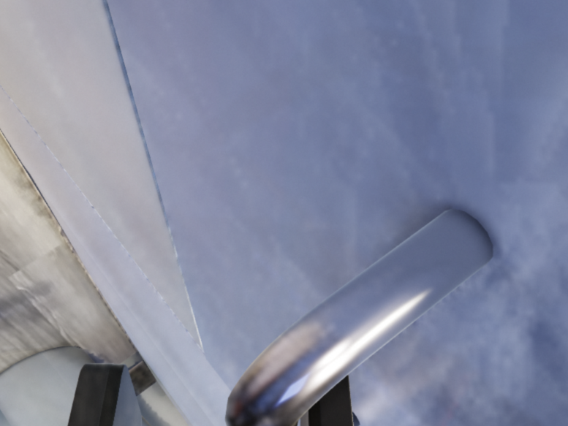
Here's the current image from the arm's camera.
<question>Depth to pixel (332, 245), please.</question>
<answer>104mm</answer>
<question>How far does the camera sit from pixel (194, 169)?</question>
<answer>145mm</answer>
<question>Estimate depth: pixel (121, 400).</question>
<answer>101mm</answer>
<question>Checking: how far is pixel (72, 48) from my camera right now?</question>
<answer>180mm</answer>
